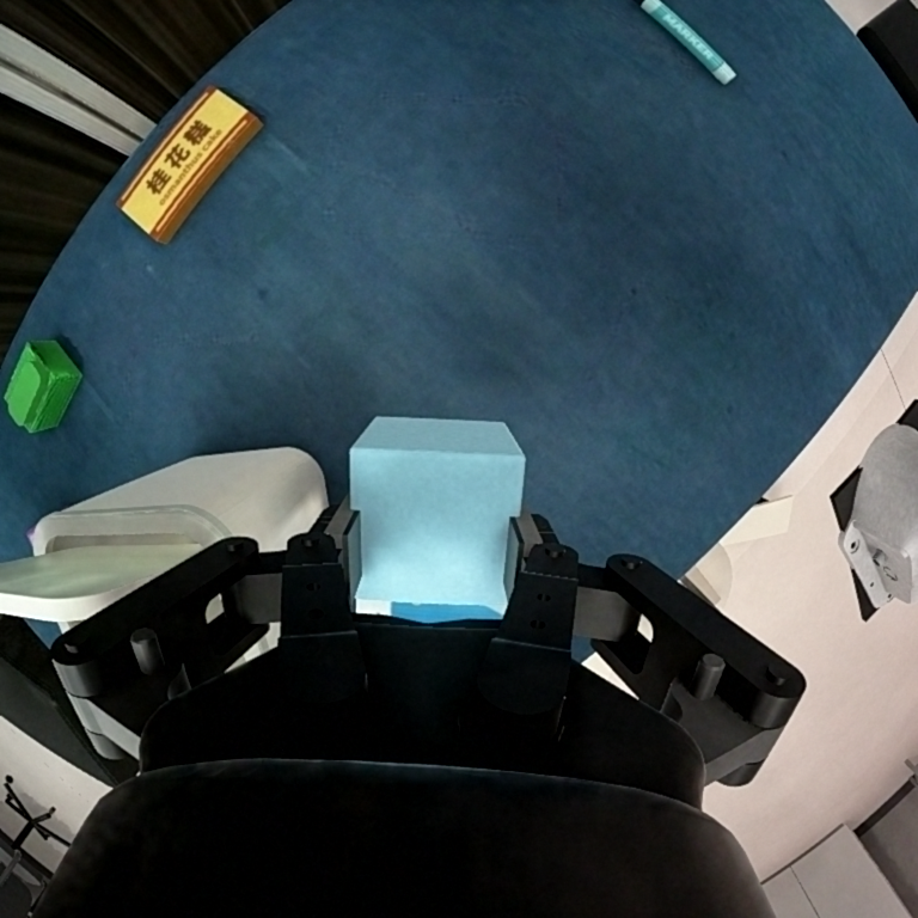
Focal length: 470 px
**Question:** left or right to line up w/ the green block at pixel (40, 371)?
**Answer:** Should be left.

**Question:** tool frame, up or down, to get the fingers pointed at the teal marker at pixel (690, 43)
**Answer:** Shift up.

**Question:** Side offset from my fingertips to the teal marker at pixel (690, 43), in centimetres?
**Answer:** Estimate: 20.8 cm right.

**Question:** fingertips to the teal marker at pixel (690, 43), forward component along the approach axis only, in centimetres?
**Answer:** Something like 19.5 cm.

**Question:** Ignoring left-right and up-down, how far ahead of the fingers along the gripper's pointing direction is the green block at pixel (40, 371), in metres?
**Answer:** Around 0.149 m forward.

